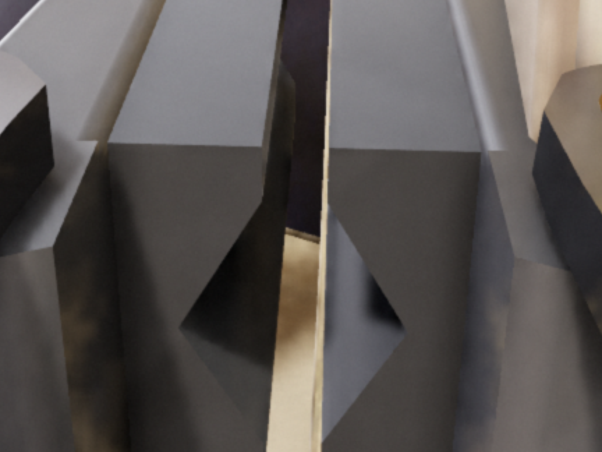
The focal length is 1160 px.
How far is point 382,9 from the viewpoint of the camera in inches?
2.96

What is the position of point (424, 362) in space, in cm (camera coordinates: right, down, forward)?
(0.7, 0.7, 6.3)

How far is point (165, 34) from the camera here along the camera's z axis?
0.070 metres

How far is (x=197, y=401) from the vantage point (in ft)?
0.212

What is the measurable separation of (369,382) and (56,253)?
23 mm

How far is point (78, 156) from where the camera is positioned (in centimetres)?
5.3

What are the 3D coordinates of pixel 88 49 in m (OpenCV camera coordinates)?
(-0.012, -0.010, 0.065)

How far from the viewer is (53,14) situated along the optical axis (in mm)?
70

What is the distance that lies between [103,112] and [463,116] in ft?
0.060

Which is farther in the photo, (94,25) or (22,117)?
(94,25)

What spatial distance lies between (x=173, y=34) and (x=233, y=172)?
16mm

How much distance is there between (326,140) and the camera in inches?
8.00

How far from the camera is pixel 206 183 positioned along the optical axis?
0.190 ft

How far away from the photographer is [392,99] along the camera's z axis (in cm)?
6.2

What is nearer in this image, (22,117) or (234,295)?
(22,117)

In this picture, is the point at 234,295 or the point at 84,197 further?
the point at 234,295

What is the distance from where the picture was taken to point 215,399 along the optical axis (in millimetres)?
64

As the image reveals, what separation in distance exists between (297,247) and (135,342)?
1.240ft

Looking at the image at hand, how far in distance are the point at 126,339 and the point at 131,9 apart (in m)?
0.021

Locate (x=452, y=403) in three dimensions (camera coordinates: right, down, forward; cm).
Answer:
(0.8, 1.0, 6.4)
